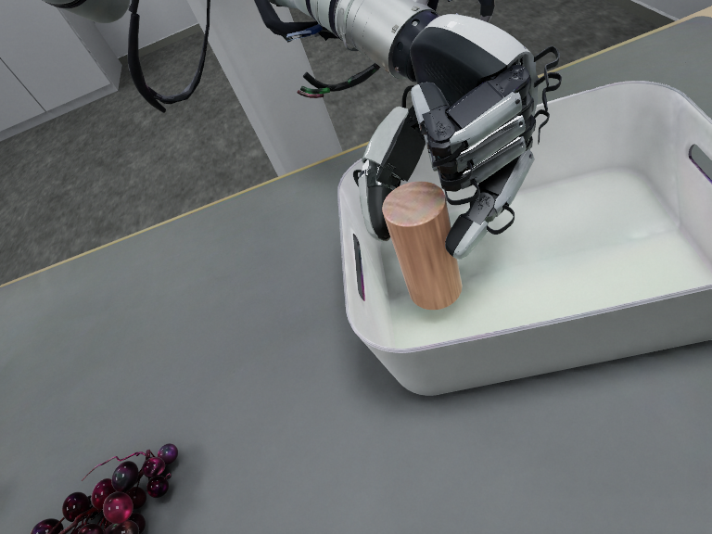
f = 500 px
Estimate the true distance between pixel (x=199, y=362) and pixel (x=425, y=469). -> Approximately 0.241 m
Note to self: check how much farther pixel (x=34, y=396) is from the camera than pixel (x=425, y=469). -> Approximately 0.159 m
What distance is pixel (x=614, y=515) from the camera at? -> Approximately 0.303 m
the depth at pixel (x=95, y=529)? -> Approximately 0.347 m
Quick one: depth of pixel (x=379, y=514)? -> Approximately 0.342 m
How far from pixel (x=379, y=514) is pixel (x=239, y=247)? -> Approximately 0.336 m
